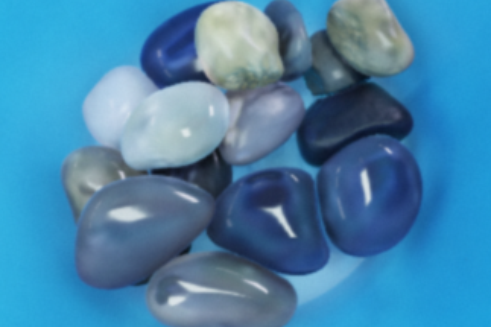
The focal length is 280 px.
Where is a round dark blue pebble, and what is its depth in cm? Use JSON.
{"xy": [361, 204], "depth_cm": 11.0}
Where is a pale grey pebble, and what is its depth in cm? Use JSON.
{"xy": [204, 114], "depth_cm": 11.1}
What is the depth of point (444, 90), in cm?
11.5
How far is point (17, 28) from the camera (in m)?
0.106
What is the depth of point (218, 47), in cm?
11.2
